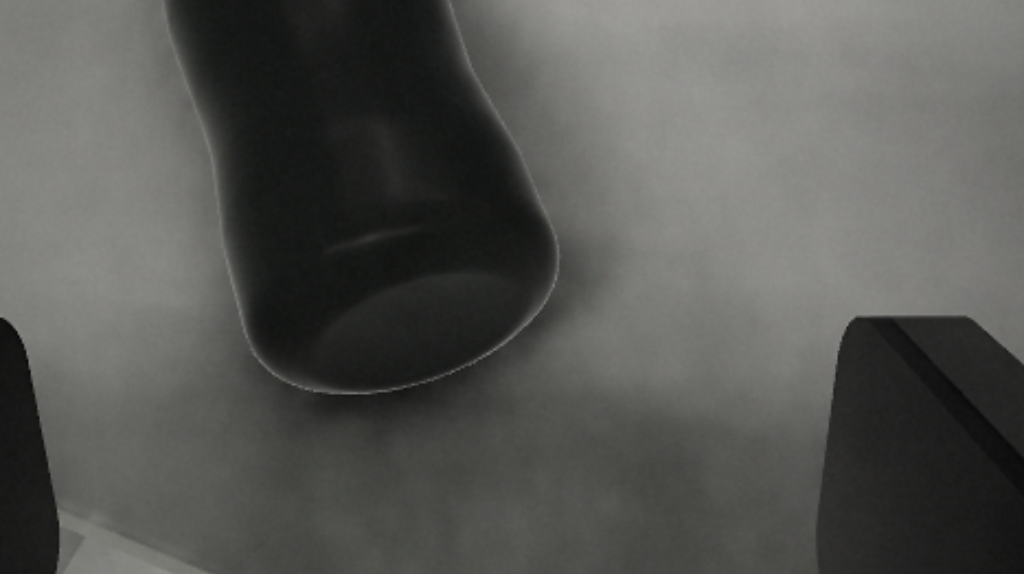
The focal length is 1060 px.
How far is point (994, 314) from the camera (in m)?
0.127
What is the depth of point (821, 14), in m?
0.147
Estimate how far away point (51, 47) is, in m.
0.133
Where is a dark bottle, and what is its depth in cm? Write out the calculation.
Position in the image: (362, 64)
Opposite edges: (208, 149), (479, 81)
Size in the image = √((479 - 208)² + (149 - 81)²) = 279 px
Actual size ≈ 2.7 cm
Depth = focal length × actual size / size in the image = 1060 × 2.7 / 279 = 10.3 cm
